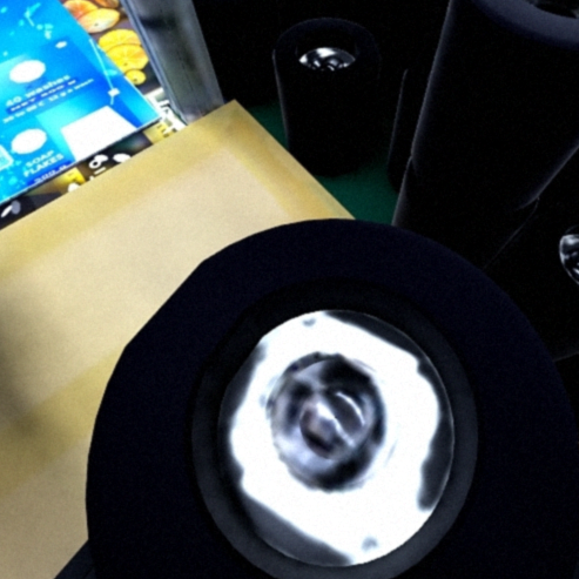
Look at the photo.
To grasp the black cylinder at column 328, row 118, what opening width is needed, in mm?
85 mm.
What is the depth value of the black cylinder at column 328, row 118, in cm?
29.5 cm.
